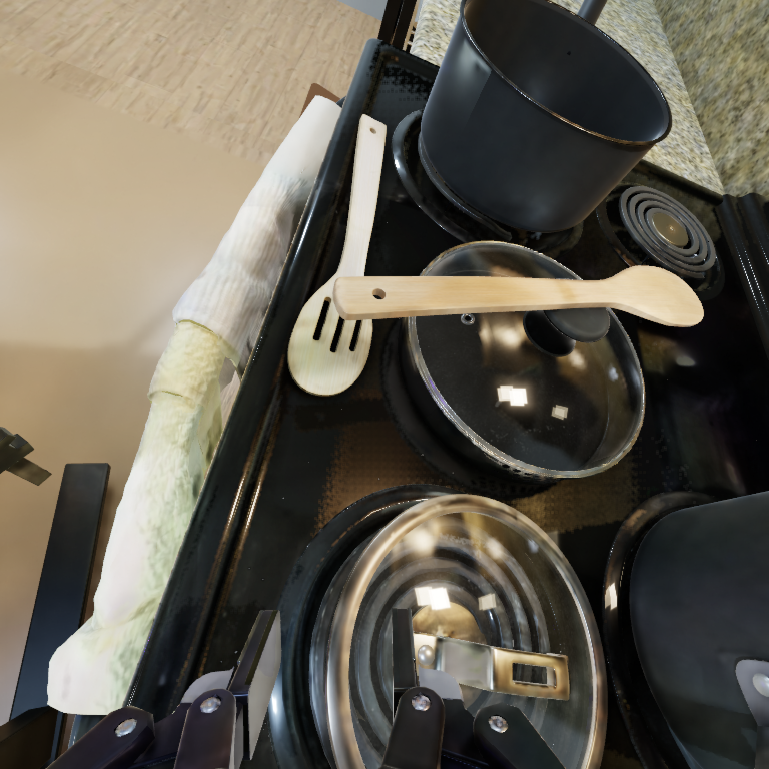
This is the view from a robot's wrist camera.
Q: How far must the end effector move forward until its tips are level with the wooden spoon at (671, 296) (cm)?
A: Roughly 17.2cm ahead of the tips.
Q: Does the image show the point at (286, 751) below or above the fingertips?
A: In the image, the point at (286, 751) is below the fingertips.
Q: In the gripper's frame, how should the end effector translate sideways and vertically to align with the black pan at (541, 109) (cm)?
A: The gripper should go 13.3cm to the right and 27.7cm up.
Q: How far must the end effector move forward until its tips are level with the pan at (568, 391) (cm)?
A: Roughly 14.4cm ahead of the tips.
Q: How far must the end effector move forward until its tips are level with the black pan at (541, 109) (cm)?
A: Roughly 18.4cm ahead of the tips.
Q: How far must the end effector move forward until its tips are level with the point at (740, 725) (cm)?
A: Roughly 4.2cm ahead of the tips.
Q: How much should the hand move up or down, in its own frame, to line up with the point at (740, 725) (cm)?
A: The up/down offset of the point at (740, 725) from the tool axis, in the gripper's frame, is 8.0cm down.
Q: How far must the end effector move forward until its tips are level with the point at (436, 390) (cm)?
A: Roughly 13.0cm ahead of the tips.
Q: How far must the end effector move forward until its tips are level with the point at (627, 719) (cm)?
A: Roughly 8.9cm ahead of the tips.
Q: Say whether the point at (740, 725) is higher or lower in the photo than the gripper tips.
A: In the photo, the point at (740, 725) appears lower than the gripper tips.
